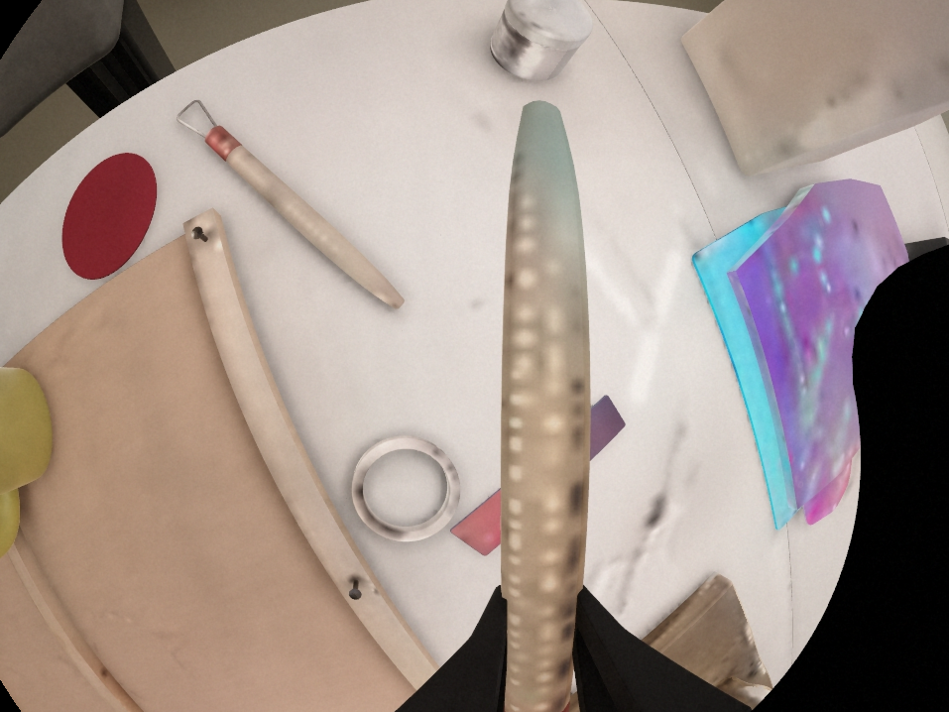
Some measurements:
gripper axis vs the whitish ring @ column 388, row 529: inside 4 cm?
No.

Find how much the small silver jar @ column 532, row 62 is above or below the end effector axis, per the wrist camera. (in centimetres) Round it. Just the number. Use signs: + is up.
25

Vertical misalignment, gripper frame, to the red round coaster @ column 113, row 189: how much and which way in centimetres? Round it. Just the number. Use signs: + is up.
17

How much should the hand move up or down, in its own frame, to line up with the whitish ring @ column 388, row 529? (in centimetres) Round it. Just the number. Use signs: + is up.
-4

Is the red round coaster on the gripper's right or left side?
left

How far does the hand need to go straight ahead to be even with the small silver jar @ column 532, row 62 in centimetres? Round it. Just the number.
18

